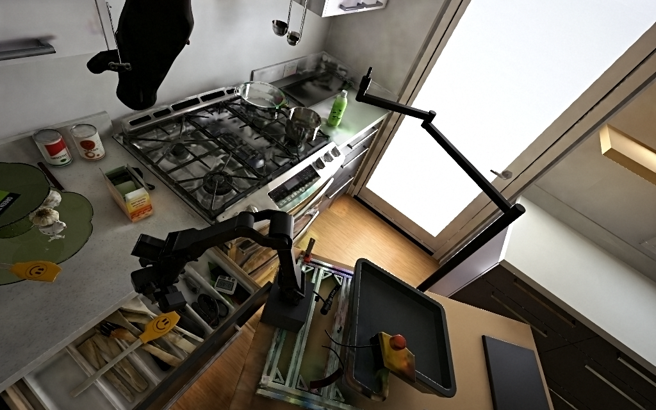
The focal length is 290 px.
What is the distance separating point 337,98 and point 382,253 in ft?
4.278

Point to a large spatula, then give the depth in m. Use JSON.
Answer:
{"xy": [172, 318], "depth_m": 0.915}

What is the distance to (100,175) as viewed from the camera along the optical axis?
1.048 m

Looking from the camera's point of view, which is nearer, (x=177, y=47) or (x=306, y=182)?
(x=177, y=47)

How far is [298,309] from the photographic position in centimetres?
95.2

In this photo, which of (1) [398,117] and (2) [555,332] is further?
(1) [398,117]

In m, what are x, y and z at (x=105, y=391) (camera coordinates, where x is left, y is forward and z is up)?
(0.596, 0.775, -0.500)

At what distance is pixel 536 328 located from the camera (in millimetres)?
1453

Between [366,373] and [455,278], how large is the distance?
1.189 metres

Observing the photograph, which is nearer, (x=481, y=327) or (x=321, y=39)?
(x=481, y=327)

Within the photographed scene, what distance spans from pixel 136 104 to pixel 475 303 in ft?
6.013

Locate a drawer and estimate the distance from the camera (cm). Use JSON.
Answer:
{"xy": [191, 364], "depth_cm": 81.6}

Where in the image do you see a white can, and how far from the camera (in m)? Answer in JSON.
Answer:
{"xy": [83, 141], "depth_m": 1.008}

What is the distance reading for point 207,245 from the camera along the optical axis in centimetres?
69.4

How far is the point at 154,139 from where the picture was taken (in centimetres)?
116.8

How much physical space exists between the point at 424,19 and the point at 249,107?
3.606 ft

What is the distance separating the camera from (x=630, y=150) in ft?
4.061

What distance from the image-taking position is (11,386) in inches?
29.12

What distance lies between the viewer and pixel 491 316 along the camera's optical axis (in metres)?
1.328

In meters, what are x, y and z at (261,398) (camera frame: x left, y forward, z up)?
(0.210, 0.905, -0.607)
